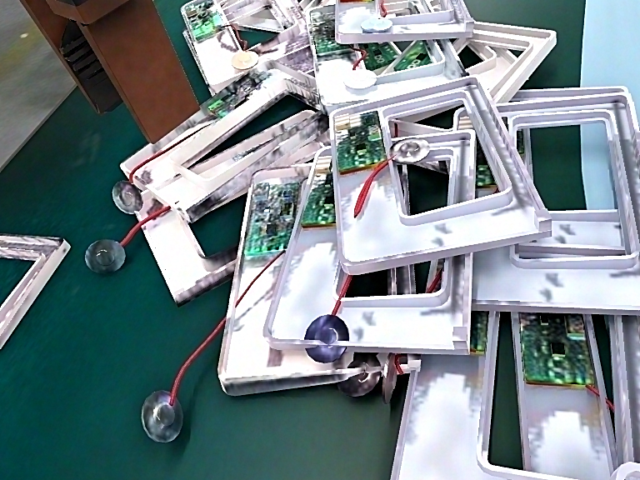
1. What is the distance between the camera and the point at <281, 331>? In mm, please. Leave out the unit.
178
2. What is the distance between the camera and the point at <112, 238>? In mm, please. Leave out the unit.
240
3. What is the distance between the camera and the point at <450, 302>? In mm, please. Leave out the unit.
166
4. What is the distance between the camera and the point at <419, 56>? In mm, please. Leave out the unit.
270
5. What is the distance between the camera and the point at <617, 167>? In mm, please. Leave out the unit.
190
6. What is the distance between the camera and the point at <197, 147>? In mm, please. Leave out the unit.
262
